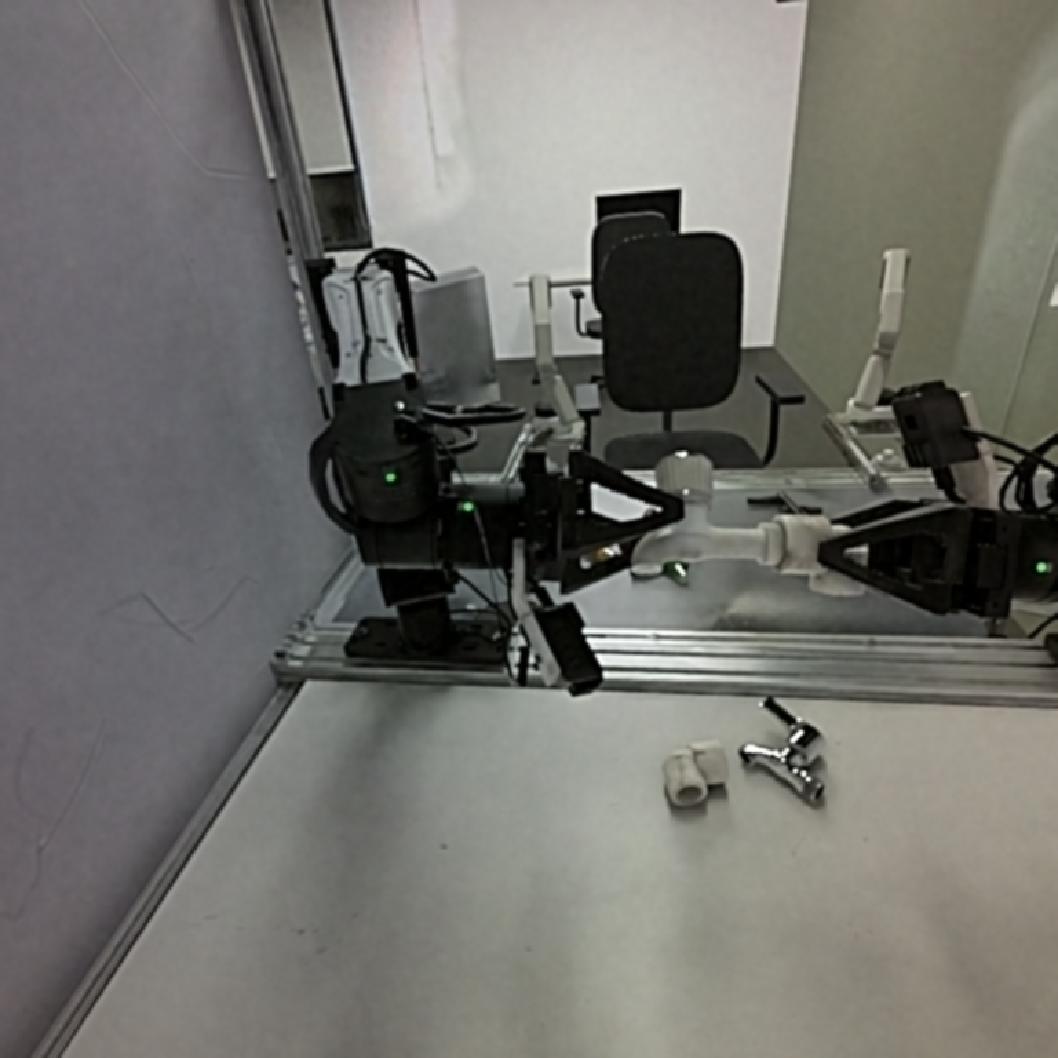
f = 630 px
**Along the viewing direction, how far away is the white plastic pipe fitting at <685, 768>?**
57.0 cm.

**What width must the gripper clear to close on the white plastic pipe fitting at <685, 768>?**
5.9 cm.

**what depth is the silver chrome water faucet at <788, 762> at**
58.3 cm.

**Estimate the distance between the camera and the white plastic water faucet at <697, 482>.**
41.4 cm.

